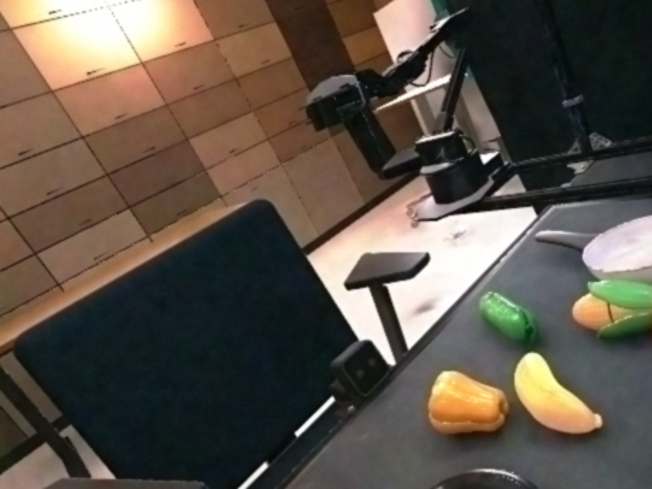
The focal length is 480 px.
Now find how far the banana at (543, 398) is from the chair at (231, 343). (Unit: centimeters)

73.4cm

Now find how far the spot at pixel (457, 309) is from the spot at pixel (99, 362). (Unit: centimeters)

61.9cm

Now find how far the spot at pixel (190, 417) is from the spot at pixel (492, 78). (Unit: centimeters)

84.3cm

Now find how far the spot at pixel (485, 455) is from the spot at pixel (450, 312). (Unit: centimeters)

23.8cm

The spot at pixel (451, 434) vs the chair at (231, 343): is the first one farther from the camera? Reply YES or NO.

NO

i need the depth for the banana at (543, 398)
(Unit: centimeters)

33.2cm

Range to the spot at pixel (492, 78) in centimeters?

88.5cm

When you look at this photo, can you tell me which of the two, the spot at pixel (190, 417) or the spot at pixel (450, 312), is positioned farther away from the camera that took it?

the spot at pixel (190, 417)

